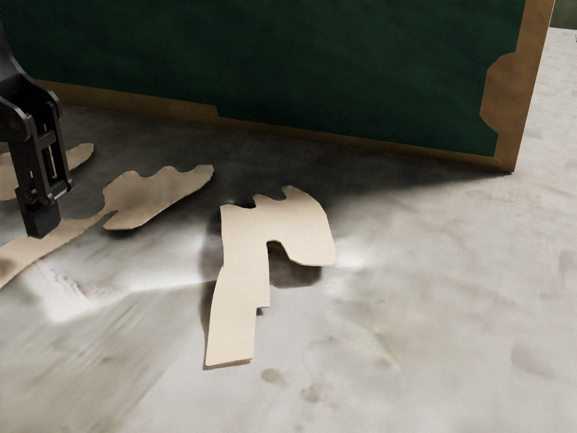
**i need the depth for the point at 158,87
Use centimeters. Tell me briefly.**
Close to 52.8cm.

**i need the depth for the point at 301,122
Use centimeters. Tell me briefly.**
Close to 51.0cm.

**i need the depth for the point at 67,154
Use centimeters. Tell me briefly.**
Close to 47.0cm.

**i need the depth for the point at 89,73
Use centimeters. Tell me briefly.**
Close to 54.0cm.

**i need the depth for the point at 229,105
Use centimeters. Tell me briefly.**
Close to 51.9cm.

**i need the depth for the point at 118,30
Use centimeters. Tell me briefly.**
Close to 49.0cm.

**Roughly how far is the point at 229,105 from the point at 192,1 in the actual scene? Use centimeters. Tell me briefly.**
10.0cm or so.

